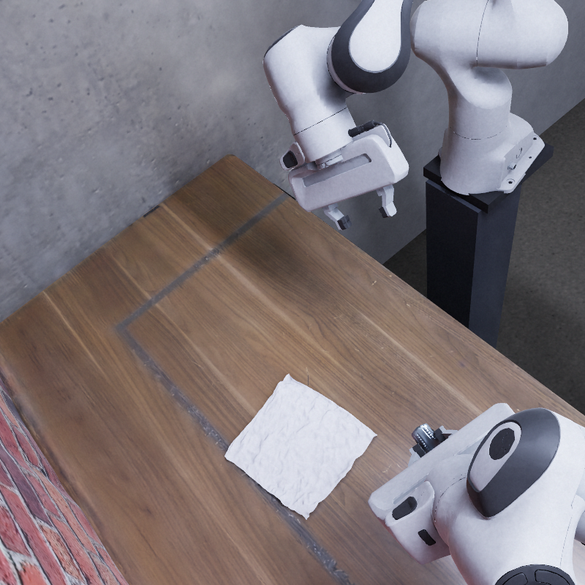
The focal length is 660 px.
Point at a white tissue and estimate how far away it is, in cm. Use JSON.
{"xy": [283, 443], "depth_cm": 116.3}
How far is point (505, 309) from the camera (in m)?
2.168
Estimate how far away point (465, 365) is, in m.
1.169
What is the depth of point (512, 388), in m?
1.125
